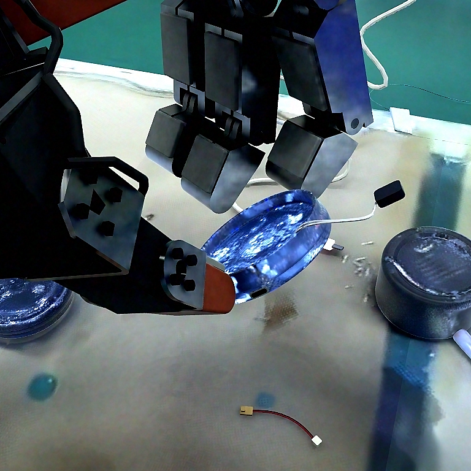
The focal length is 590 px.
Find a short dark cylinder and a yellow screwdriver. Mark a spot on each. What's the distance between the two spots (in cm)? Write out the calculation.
Short dark cylinder: pixel (441, 288), depth ≈ 34.1 cm
Yellow screwdriver: pixel (470, 343), depth ≈ 34.2 cm
Offset in the image plane ≈ 3.6 cm
Depth offset = 34.2 − 34.1 = 0.1 cm
Distance = √(offset in the image plane² + depth offset²) = √(3.6² + 0.1²) = 3.6 cm
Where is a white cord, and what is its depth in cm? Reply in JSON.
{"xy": [408, 3], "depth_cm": 41.7}
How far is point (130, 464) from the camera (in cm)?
30.8
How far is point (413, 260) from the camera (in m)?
0.356
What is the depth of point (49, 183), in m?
0.146
